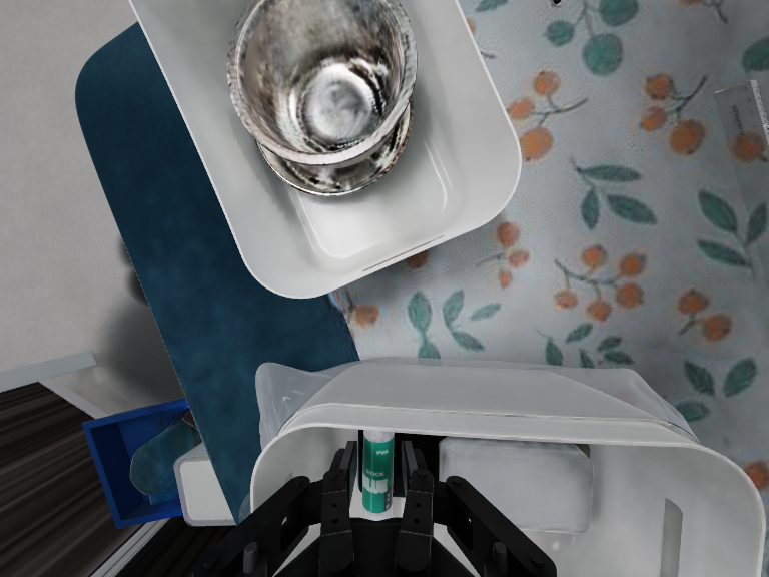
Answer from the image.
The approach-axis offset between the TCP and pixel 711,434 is 4cm.
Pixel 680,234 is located 30cm from the end effector's fingertips.
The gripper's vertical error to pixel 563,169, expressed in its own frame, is 22cm up.
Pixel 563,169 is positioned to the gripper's right.
